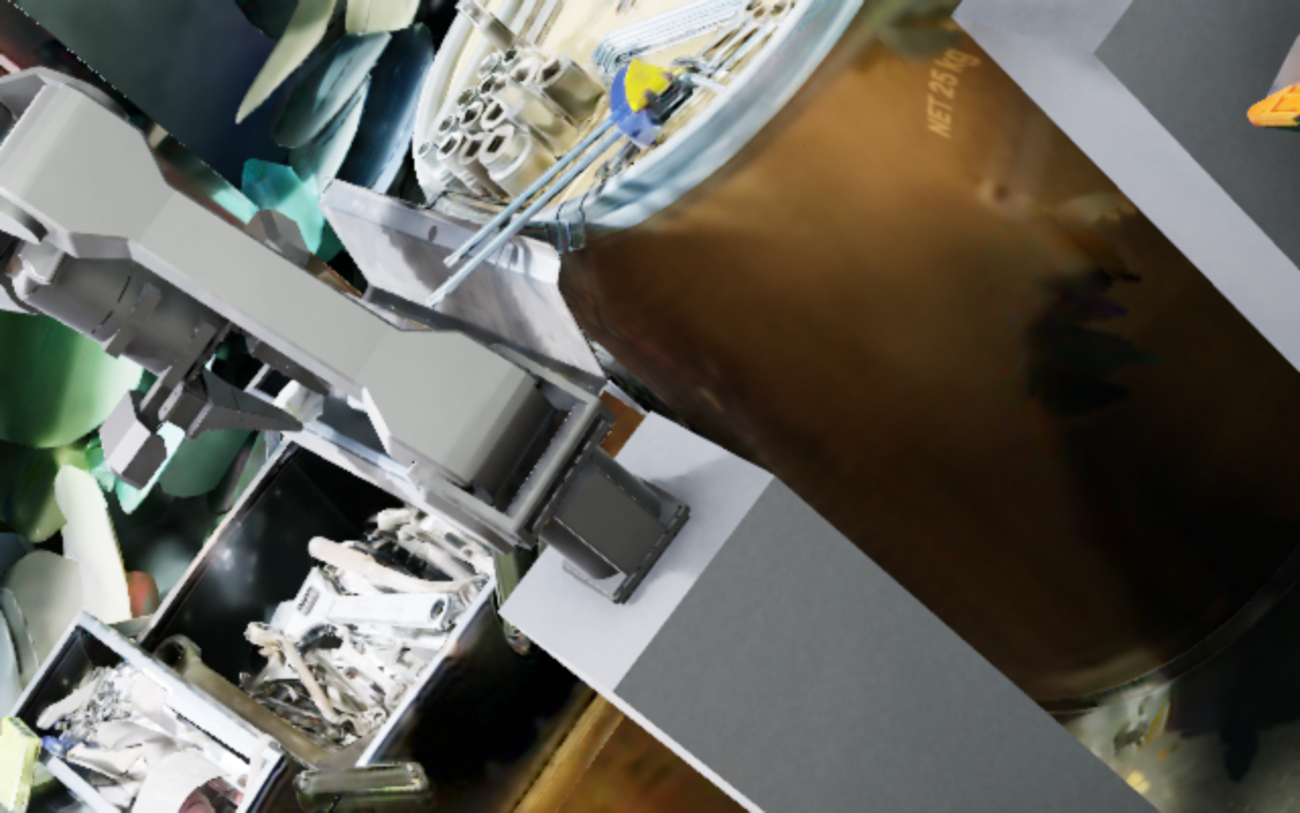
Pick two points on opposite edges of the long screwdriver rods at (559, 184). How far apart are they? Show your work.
Physical size ≈ 17.5 cm
Opposite edges: (428, 305), (637, 114)
Apparent size = √((637 − 428)² + (305 − 114)²) = 283 px
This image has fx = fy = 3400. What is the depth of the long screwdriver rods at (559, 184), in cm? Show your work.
Distance = focal length × physical size / apparent size = 3400 × 17.5 / 283 = 210.2 cm
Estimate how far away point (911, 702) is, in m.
1.84
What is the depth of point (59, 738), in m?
2.29
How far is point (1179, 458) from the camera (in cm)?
226.5
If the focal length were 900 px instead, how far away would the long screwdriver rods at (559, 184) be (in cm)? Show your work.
Distance = focal length × physical size / apparent size = 900 × 17.5 / 283 = 55.7 cm
